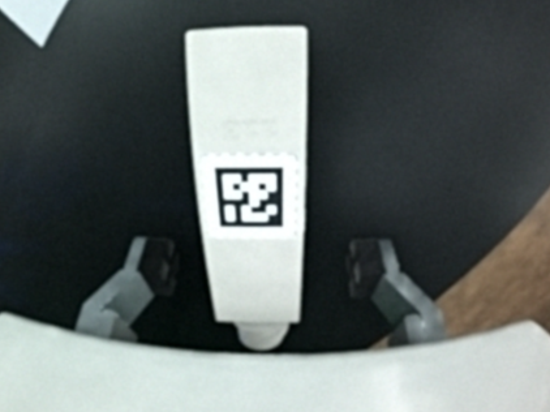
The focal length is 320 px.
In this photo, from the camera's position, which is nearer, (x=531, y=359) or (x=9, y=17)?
(x=531, y=359)

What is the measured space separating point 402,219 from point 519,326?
0.069m

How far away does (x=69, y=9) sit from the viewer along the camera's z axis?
0.091 m

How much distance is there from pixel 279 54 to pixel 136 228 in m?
0.101

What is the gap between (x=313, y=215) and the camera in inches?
5.15

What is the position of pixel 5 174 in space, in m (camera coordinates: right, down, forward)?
(-0.140, -0.013, 0.123)

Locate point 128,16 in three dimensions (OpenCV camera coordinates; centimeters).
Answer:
(-5.5, -6.9, 9.4)

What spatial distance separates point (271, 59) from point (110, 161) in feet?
0.278

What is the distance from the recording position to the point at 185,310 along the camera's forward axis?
158 mm

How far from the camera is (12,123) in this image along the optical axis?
0.111 metres

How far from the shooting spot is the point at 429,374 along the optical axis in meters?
0.071

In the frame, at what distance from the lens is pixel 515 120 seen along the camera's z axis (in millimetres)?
110

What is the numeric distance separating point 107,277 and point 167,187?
6.8 centimetres

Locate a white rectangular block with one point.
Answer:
[254, 189]

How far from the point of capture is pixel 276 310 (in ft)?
0.369

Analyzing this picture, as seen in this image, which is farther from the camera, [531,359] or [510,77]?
[510,77]

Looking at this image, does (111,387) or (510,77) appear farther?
(510,77)

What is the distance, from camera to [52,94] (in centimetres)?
10.6
